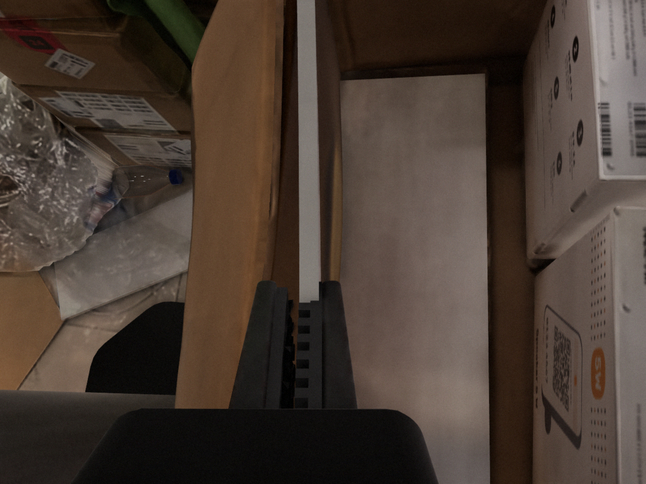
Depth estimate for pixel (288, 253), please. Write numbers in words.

two hundred ninety-four millimetres

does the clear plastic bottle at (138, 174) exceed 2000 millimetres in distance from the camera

no

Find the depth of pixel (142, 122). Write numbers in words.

one thousand one hundred ninety-eight millimetres

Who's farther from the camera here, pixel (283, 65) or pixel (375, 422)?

pixel (283, 65)

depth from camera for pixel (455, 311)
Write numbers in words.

four hundred millimetres

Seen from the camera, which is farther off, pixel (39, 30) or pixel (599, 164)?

pixel (39, 30)

